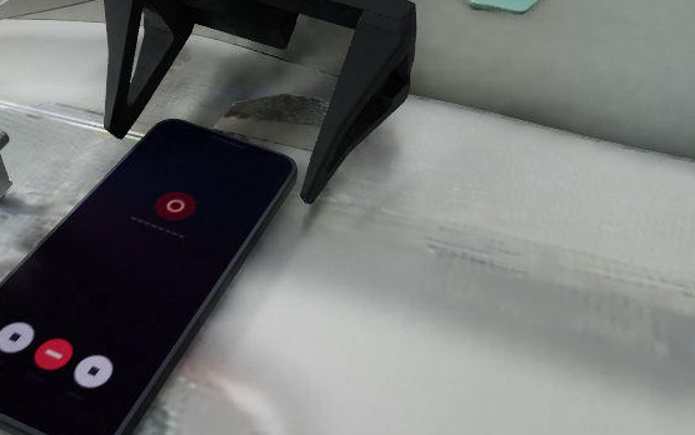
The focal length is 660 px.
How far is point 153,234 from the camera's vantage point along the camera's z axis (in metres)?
0.269

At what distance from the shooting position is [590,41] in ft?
1.190

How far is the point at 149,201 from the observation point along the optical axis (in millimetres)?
281

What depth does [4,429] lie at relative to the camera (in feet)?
0.698

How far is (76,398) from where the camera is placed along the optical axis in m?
0.217

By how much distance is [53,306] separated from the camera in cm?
24.0

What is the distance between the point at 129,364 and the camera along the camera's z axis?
22.8 cm

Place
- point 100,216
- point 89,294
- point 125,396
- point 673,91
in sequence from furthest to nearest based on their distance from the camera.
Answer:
1. point 673,91
2. point 100,216
3. point 89,294
4. point 125,396

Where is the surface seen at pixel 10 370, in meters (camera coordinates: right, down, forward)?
(-0.113, 0.051, 0.221)

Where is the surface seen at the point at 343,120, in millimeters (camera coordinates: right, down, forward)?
(-2, -39, 268)

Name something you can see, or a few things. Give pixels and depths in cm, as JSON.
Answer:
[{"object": "black phone", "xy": [96, 300], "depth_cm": 24.4}]

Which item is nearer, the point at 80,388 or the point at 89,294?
the point at 80,388

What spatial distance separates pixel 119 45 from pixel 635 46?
0.880 ft

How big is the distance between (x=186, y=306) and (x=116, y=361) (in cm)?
3.2

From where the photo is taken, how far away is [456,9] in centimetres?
37.2

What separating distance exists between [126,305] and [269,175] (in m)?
0.089

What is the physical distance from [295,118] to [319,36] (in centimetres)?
8.1

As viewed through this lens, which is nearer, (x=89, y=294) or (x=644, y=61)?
(x=89, y=294)
